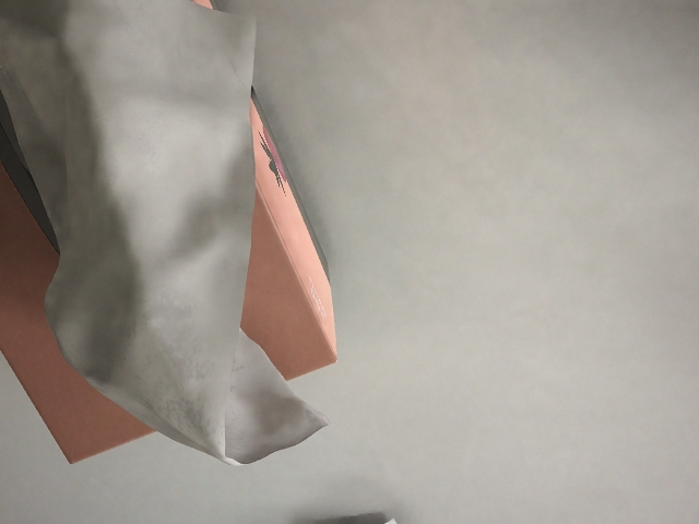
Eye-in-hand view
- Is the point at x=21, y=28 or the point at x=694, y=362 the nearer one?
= point at x=21, y=28
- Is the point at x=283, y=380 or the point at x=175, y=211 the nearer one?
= point at x=175, y=211
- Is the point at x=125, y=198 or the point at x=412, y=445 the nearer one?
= point at x=125, y=198
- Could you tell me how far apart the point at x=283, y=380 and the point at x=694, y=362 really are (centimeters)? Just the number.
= 29.9
